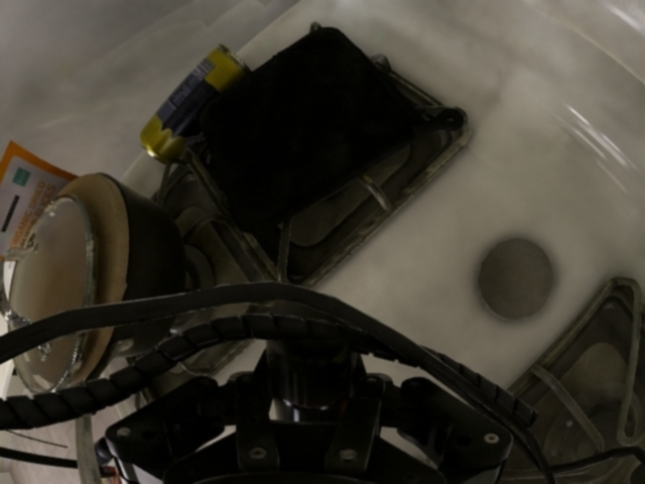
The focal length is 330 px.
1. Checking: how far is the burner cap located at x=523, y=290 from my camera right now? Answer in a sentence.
From where the picture was taken, the burner cap located at x=523, y=290 is about 8.4 in away.
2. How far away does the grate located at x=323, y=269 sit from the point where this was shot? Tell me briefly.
The grate located at x=323, y=269 sits 10.6 in from the camera.
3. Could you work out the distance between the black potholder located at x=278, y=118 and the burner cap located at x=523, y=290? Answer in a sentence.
The estimated distance from the burner cap located at x=523, y=290 to the black potholder located at x=278, y=118 is 9.7 in.
